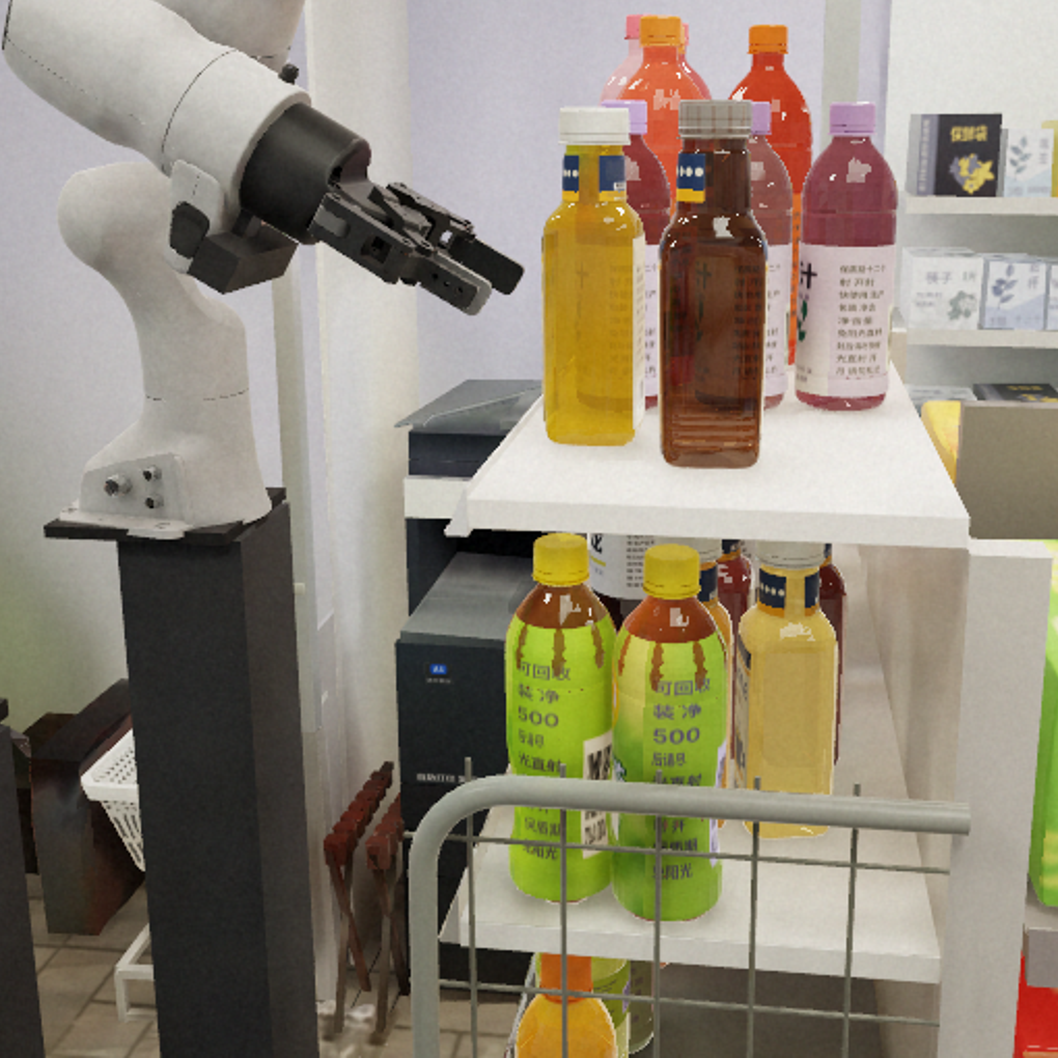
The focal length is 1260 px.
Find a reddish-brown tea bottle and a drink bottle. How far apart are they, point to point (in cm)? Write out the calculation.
Reddish-brown tea bottle: pixel (714, 374), depth ≈ 69.3 cm
Drink bottle: pixel (691, 677), depth ≈ 67.4 cm
Difference across the image ≈ 16.3 cm
Depth difference = 69.3 − 67.4 = 1.9 cm
Straight-line distance = √(difference across the image² + depth difference²) = √(16.3² + 1.9²) = 16.4 cm
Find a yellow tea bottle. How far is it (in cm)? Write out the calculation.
Location: (598, 260)
Edges: (593, 143), (593, 446)
Size in pixels = 446 − 143 = 303 px
Physical size ≈ 17.8 cm
Depth = focal length × physical size / size in pixels = 1260 × 17.8 / 303 = 74.0 cm
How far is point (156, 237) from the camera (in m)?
1.273
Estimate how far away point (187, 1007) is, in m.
1.477
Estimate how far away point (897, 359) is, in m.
1.293
